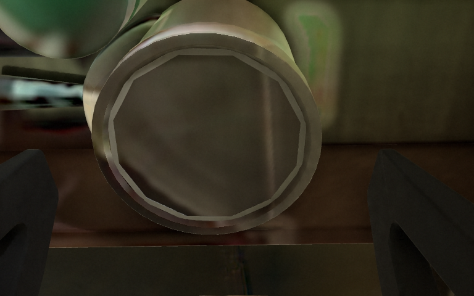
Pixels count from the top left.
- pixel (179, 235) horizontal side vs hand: left
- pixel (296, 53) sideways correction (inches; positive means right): 1
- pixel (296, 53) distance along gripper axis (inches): 2
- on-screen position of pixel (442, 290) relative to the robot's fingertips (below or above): below
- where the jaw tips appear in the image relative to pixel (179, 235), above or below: above
